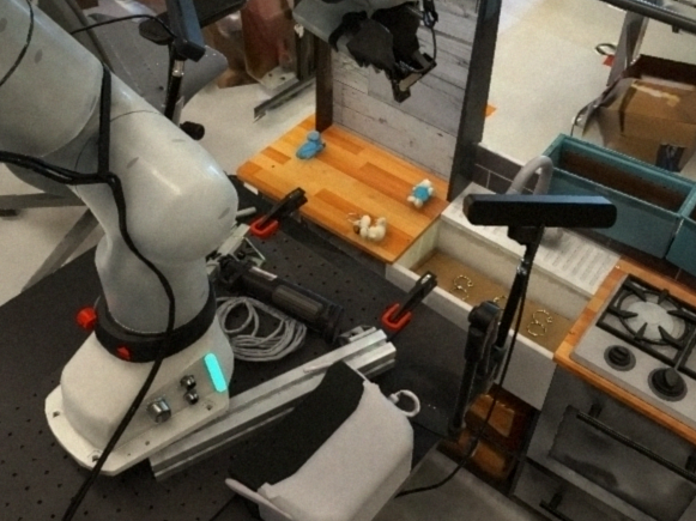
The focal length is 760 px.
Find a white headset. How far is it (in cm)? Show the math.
Location: (364, 441)
Edge pixels: (283, 417), (388, 499)
Size in the image = sqrt((388 - 283)^2 + (499 - 417)^2) = 133 px
True size ≈ 15.3 cm
Distance from the camera = focal length * true size / size in the image = 760 * 15.3 / 133 = 87.4 cm
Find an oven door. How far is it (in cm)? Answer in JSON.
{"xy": [624, 477], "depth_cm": 132.7}
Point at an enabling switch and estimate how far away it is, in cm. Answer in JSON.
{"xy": [309, 309], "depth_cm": 103.4}
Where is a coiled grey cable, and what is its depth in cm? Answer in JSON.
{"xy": [270, 355], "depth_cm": 100.9}
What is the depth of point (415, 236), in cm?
142.5
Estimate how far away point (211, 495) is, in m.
0.89
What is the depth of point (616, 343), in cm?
124.8
